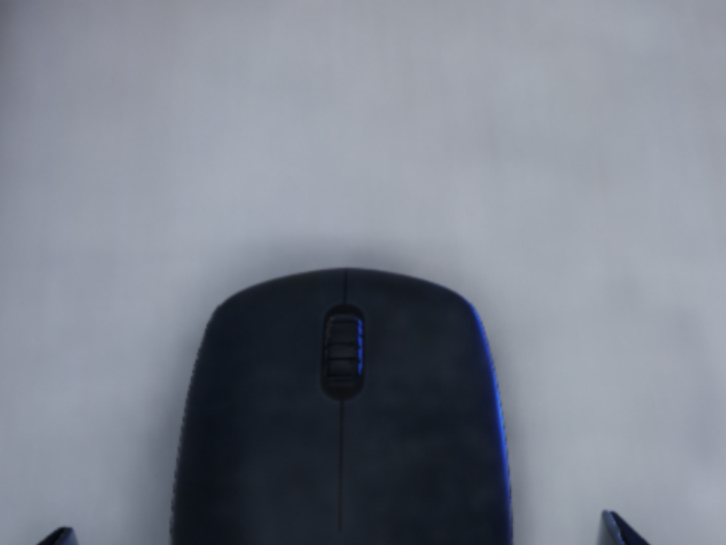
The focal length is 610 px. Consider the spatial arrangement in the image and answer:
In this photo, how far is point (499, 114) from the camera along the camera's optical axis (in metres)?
0.158

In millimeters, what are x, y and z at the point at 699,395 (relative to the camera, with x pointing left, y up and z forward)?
(-78, -28, 133)

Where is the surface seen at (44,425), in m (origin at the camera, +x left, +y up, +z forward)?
(0.069, -0.033, 0.134)

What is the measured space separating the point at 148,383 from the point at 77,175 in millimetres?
55

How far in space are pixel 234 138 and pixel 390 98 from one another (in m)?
0.041

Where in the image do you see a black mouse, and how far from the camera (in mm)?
(350, 483), 98 mm

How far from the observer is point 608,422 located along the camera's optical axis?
131 millimetres

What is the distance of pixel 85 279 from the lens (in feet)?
0.476

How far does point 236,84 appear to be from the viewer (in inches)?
6.40

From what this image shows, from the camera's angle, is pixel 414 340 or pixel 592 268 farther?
pixel 592 268

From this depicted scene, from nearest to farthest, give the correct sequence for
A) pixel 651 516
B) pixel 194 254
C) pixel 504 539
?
pixel 504 539 < pixel 651 516 < pixel 194 254

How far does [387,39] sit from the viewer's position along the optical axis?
0.167m

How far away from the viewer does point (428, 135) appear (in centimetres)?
15.7

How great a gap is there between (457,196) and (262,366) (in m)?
0.068

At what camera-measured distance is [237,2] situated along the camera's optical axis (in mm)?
171

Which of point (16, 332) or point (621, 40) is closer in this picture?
point (16, 332)

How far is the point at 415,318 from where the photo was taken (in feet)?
0.389

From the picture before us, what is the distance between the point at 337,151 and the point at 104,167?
0.185 feet
